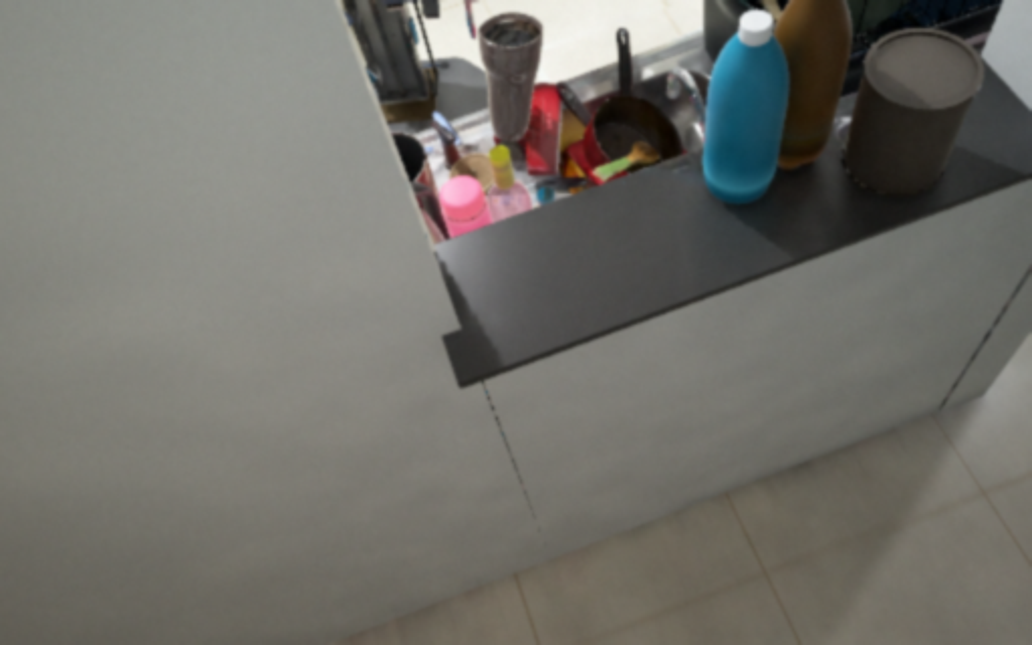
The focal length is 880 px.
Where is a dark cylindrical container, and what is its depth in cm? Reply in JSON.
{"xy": [922, 67], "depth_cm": 113.4}
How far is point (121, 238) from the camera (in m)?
0.892
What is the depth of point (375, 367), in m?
1.245
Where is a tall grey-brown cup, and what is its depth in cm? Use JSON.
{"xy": [500, 41], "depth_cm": 161.8}
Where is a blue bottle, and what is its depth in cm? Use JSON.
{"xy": [758, 123], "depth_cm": 112.3}
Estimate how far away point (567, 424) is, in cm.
161.5
